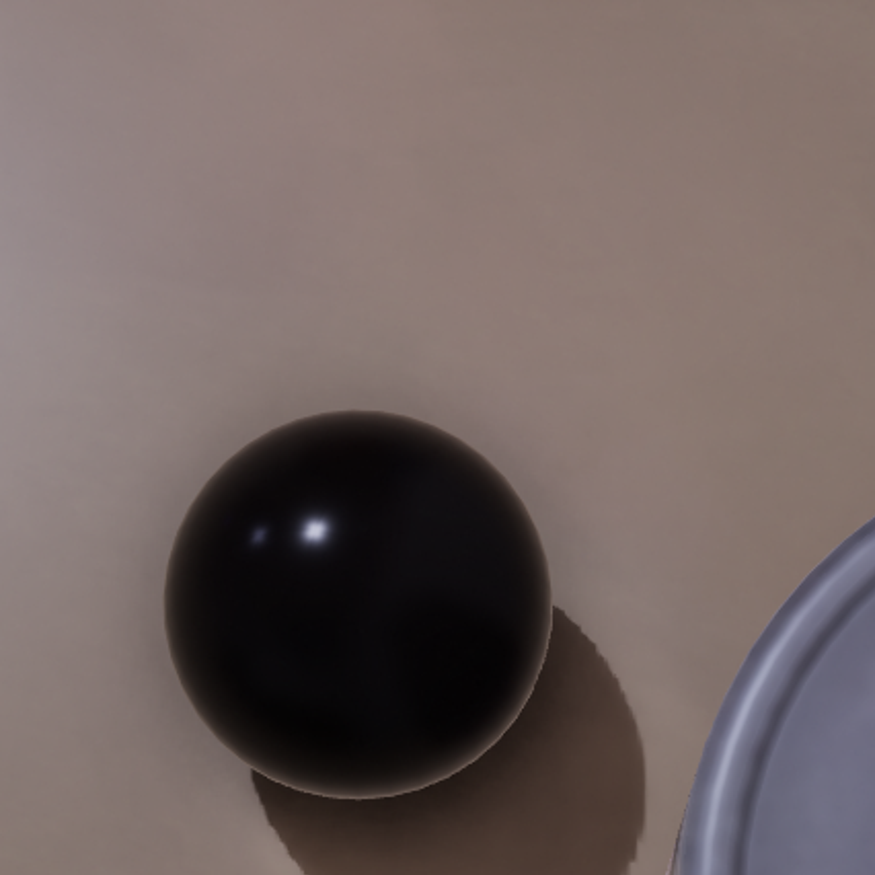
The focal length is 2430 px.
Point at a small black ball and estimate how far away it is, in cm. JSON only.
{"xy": [424, 598], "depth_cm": 27.8}
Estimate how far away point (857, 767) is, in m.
0.197
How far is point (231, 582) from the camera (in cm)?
28.2
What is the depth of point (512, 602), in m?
0.285
